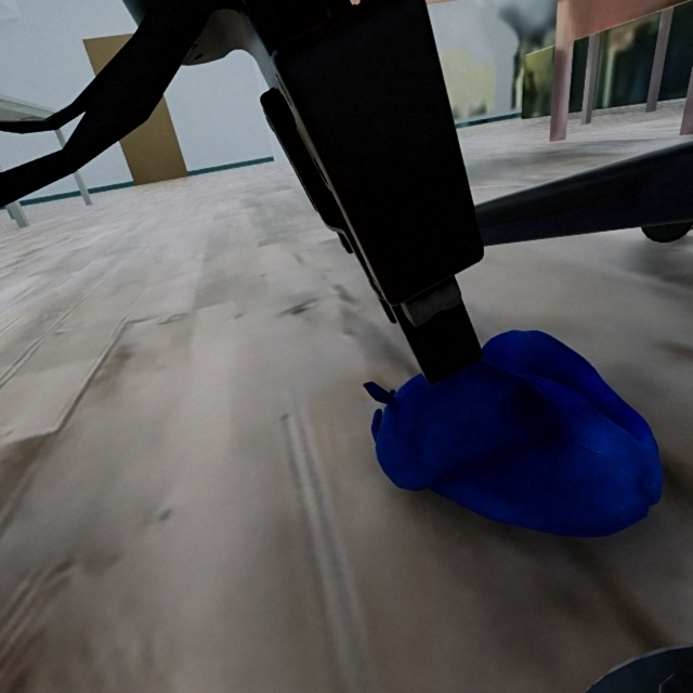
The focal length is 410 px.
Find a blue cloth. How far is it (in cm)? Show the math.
Pixel: (541, 407)
Endpoints: (404, 489), (629, 407)
Size in pixels = √((629 - 404)² + (489 - 407)²) = 239 px
Actual size ≈ 12.6 cm
Depth = focal length × actual size / size in pixels = 410 × 12.6 / 239 = 21.6 cm
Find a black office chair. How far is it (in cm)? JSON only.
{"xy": [558, 203], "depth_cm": 30.5}
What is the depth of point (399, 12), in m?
0.067
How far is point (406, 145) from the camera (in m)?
0.079
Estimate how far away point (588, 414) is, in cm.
20.9
